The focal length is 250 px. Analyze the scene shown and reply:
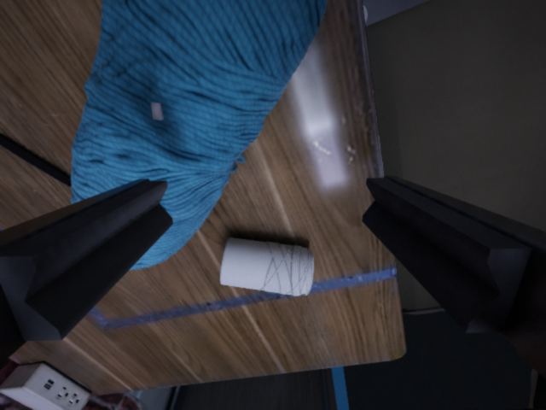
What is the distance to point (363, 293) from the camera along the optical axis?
0.34 meters

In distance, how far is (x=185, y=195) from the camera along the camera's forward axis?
175 millimetres

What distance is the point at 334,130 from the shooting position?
0.756ft

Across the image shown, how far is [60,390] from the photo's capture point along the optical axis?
1.625ft

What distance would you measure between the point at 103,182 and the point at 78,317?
13.1cm

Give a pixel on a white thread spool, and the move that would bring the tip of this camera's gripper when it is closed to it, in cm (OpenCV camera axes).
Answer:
(263,263), offset (-0.8, 6.8, 14.0)

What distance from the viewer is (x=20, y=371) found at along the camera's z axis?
1.584 feet

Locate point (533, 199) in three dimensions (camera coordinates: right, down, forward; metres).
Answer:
(1.270, -0.027, 1.210)

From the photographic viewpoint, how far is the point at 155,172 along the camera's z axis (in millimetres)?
155

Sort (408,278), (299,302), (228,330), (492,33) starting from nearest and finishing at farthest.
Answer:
(299,302)
(228,330)
(492,33)
(408,278)

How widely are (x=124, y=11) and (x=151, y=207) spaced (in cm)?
9.5

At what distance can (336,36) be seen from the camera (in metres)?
0.19

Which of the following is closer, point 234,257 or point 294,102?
point 294,102

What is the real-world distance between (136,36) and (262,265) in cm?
20.9

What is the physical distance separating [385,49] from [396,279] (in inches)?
36.69

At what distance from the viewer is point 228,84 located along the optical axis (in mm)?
131

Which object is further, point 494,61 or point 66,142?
point 494,61

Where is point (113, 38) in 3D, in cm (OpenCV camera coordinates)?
(-8.0, -8.3, 12.4)

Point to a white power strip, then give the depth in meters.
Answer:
(37, 377), 0.468 meters
